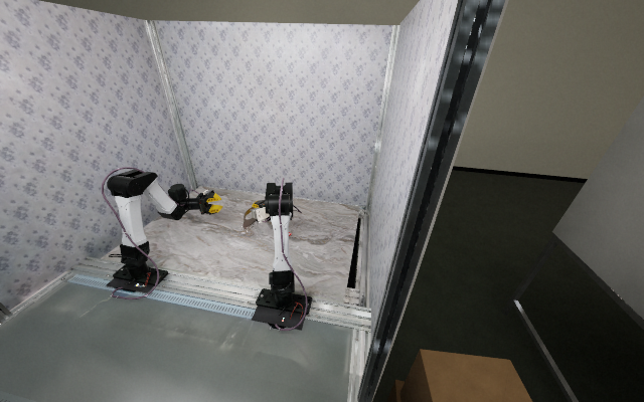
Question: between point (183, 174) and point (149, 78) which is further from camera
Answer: point (183, 174)

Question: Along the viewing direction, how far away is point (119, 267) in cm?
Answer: 100cm

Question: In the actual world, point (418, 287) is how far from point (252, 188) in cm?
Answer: 151cm

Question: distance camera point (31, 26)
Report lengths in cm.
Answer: 80cm

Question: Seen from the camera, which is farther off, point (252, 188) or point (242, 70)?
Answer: point (252, 188)

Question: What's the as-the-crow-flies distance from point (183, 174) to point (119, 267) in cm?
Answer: 73cm

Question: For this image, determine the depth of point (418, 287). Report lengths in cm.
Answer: 192cm

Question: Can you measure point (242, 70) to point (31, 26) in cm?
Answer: 72cm

